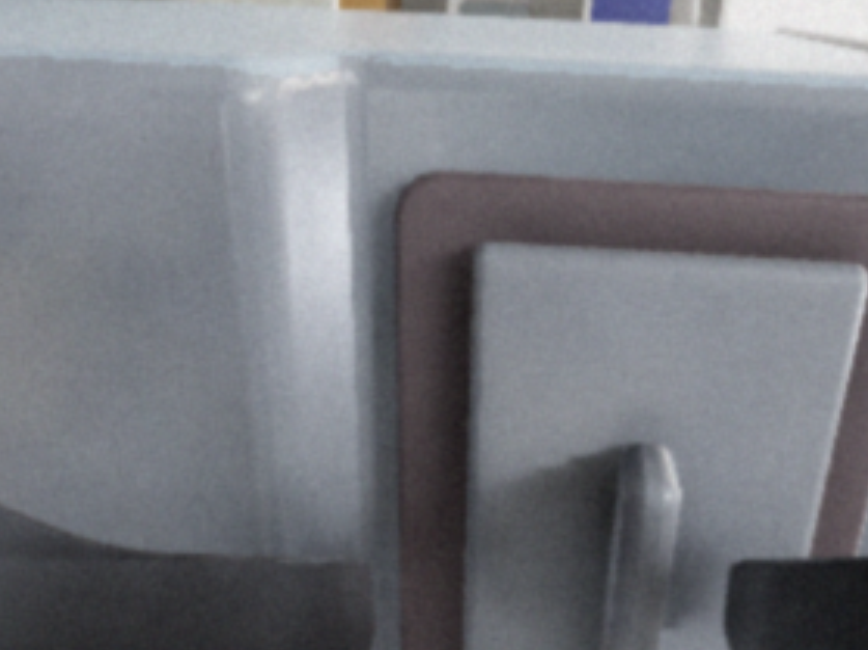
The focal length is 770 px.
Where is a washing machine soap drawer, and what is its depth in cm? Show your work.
Pixel: (682, 384)
Edge pixels: (467, 525), (811, 545)
Size in pixels = sqrt((811 - 467)**2 + (545 - 525)**2) = 345 px
Actual size ~ 4.9 cm
Distance from the camera = focal length * actual size / size in pixels = 770 * 4.9 / 345 = 10.9 cm
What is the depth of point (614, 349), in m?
0.10
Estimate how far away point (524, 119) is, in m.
0.10
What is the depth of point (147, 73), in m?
0.08
